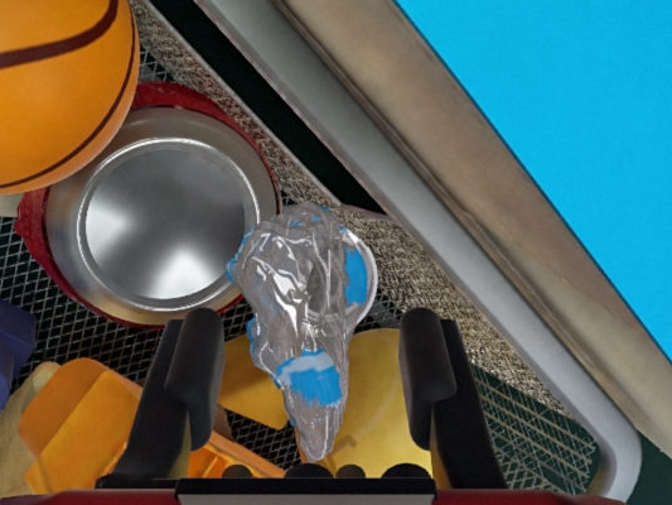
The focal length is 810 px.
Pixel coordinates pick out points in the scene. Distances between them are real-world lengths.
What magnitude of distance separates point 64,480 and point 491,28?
0.14 metres

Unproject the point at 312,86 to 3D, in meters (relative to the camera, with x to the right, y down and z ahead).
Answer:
(-0.005, -0.034, 0.167)

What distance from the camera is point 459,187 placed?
0.17 m

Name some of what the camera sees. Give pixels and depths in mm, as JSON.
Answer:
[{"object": "grey mesh bin", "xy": [298, 77], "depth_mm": 166}, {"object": "crushed clear plastic bottle", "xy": [307, 326], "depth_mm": 181}]

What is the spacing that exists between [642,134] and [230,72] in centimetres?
15.3

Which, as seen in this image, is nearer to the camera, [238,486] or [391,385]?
[238,486]

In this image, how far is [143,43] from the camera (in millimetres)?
221

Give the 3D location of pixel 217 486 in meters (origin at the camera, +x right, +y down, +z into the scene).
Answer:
(-0.017, 0.033, 0.114)

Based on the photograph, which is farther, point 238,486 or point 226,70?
point 226,70

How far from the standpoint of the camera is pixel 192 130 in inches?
7.62

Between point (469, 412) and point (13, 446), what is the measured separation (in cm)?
13.8

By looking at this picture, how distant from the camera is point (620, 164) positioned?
106mm

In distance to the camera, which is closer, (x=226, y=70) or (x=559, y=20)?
(x=559, y=20)

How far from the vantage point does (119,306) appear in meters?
0.20

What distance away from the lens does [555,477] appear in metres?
0.33

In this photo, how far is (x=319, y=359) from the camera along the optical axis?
18.3 centimetres

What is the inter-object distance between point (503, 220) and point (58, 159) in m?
0.09

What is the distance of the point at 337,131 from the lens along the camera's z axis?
0.566ft
